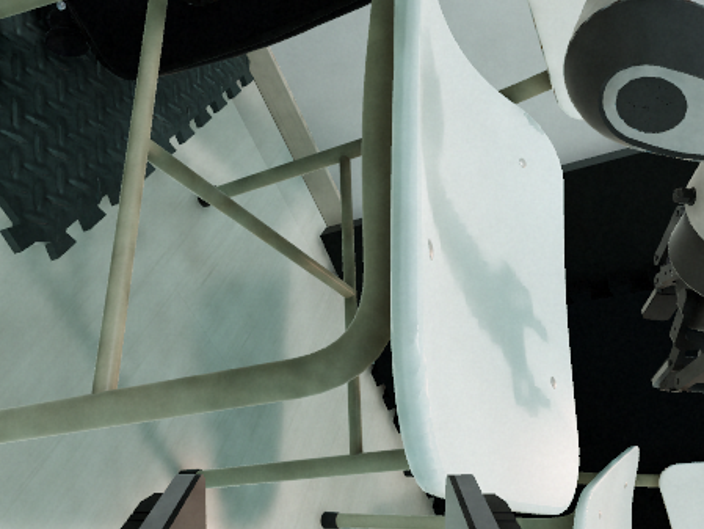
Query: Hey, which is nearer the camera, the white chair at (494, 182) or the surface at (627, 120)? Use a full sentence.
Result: Of the two, the white chair at (494, 182) and the surface at (627, 120), the one nearest the camera is the surface at (627, 120).
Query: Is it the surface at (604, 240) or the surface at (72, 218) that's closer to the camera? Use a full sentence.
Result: For the surface at (604, 240) versus the surface at (72, 218), closer to the camera is the surface at (72, 218).
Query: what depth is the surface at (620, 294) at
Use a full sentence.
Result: Relative to the camera, the surface at (620, 294) sits at a depth of 105.1 cm.
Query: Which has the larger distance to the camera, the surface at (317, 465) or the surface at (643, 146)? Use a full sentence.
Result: From the camera's viewpoint, the farther of the surface at (317, 465) and the surface at (643, 146) is the surface at (317, 465).
